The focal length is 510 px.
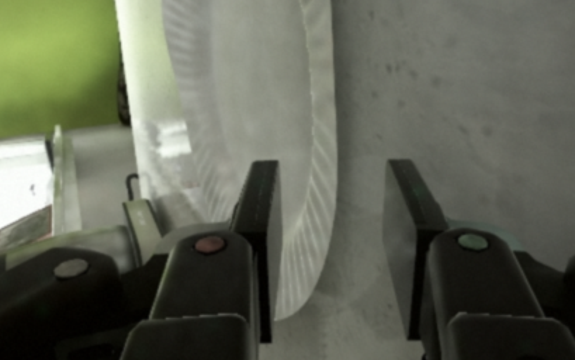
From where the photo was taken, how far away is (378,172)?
0.16m

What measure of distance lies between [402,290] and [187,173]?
0.38 m

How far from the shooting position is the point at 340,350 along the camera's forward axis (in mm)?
209

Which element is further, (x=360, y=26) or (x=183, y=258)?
(x=360, y=26)

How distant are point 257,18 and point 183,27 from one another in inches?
4.13

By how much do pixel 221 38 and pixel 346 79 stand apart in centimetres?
14.2

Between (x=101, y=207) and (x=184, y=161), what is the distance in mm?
1153

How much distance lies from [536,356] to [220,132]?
0.28 metres

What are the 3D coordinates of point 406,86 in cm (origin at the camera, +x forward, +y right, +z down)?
(13.5, 3.2, -2.5)

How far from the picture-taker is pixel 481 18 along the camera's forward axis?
0.348 ft

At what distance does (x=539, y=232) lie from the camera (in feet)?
0.34

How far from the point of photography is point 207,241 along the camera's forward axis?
0.247ft

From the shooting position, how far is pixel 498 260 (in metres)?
0.07

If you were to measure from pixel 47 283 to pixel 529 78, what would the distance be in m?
0.09

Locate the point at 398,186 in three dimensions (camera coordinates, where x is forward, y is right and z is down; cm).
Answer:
(10.0, 2.2, 0.1)

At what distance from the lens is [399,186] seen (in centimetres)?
9.9

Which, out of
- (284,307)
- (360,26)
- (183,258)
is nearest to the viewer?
(183,258)

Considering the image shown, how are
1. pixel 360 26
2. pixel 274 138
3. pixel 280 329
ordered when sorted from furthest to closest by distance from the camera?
1. pixel 280 329
2. pixel 274 138
3. pixel 360 26

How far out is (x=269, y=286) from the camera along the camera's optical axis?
8.7cm

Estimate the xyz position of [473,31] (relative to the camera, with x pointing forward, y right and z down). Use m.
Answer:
(0.109, 0.041, -0.033)

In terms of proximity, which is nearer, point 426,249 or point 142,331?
point 142,331

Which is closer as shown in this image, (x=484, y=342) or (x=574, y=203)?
(x=484, y=342)

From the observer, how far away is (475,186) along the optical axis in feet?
0.39
